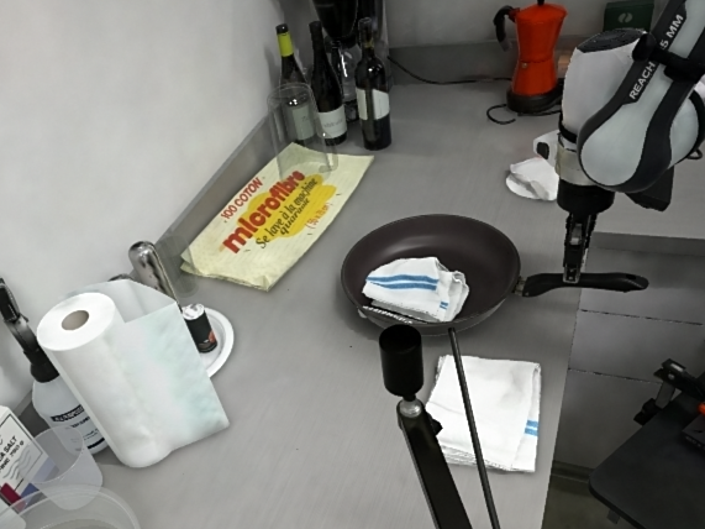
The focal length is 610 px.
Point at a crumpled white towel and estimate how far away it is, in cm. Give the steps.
Location: (431, 279)
Edge pixels: (365, 294), (467, 287)
Apparent span = sqrt((467 - 365)^2 + (294 - 287)^2) = 102 px
Real span: about 18.6 cm
Distance = focal length * real span / apparent span = 610 * 18.6 / 102 = 111.2 cm
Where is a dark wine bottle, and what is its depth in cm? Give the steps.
Location: (369, 77)
Edge pixels: (364, 18), (378, 150)
Apparent span = sqrt((378 - 364)^2 + (150 - 18)^2) = 133 px
Real span: about 30.4 cm
Distance = focal length * real span / apparent span = 610 * 30.4 / 133 = 139.4 cm
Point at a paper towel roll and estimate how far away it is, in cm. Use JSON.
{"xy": [109, 366], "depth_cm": 84.2}
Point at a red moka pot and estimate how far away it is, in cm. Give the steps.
Location: (538, 50)
Edge pixels: (526, 6), (550, 88)
Apparent span = sqrt((550 - 526)^2 + (88 - 6)^2) = 85 px
Real span: about 19.5 cm
Distance = focal length * real span / apparent span = 610 * 19.5 / 85 = 139.9 cm
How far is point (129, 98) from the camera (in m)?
1.14
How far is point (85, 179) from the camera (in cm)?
107.4
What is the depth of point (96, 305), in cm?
85.4
